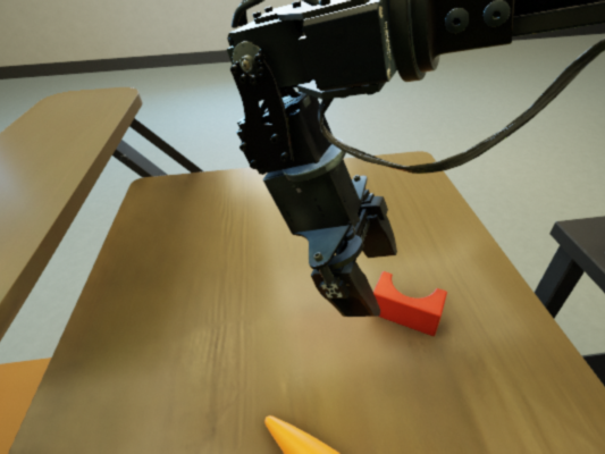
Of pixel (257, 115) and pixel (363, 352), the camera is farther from pixel (363, 352).
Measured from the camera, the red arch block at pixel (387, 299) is 316 mm away.
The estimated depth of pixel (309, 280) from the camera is 375 mm.
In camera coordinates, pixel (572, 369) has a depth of 288 mm.
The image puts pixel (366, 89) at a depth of 152 mm.
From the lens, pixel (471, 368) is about 294 mm away.
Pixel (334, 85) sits 156 mm from the camera.
